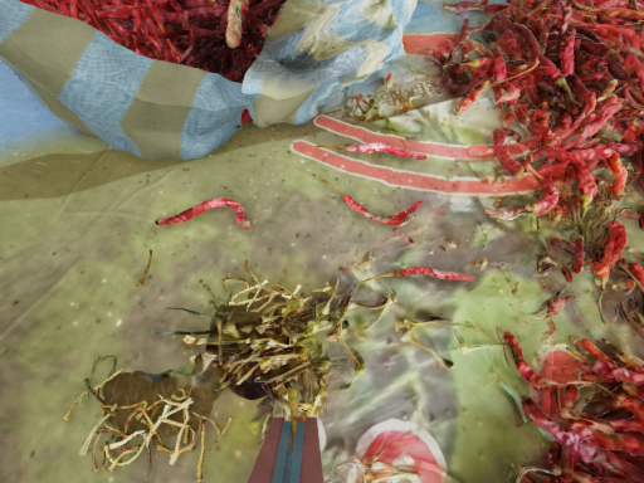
1. How much approach distance remains between the fingertips and the blue checked woven sack near (332,39)? Reply in plain English.
25.7 centimetres.
2. What left-right shift would put the TCP in line with the blue checked woven sack near (332,39)? Reply in plain English.
From here, 2.2 centimetres right.
